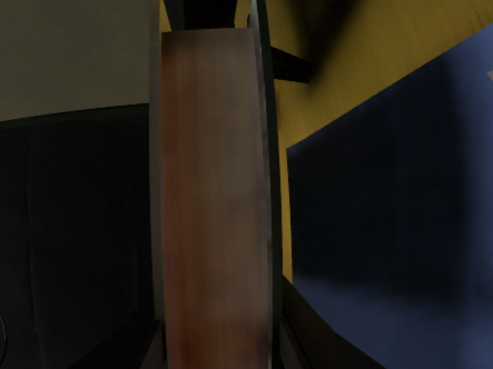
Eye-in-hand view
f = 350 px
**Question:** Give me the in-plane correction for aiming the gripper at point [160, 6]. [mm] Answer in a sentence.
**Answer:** Depth aside, aligning with point [160, 6] needs a move of 15 millimeters left and 75 millimeters up.

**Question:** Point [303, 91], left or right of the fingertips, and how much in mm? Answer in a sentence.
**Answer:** The left-right offset of point [303, 91] with respect to the end effector is 92 millimeters right.

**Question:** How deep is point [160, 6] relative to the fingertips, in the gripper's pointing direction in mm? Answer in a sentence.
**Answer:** Along the tool axis, point [160, 6] sits beyond the tool tip by 16 millimeters.

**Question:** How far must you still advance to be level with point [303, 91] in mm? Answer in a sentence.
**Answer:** Point [303, 91] lies ahead of the gripper tips, along the gripper axis, by 279 millimeters.

